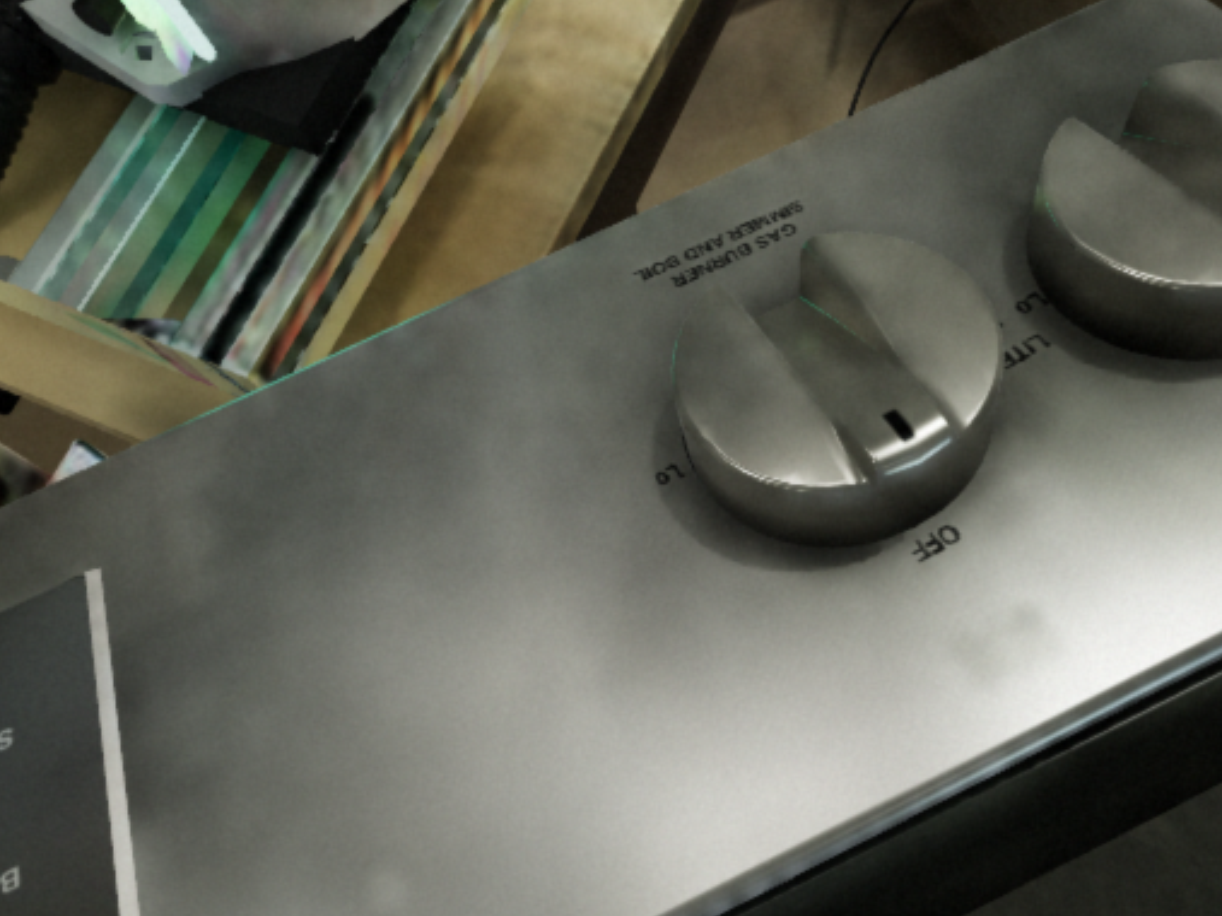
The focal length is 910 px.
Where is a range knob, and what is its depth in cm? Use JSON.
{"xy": [914, 357], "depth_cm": 13.9}
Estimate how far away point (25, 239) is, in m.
0.407
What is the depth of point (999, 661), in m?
0.132
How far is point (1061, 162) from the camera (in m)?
0.155
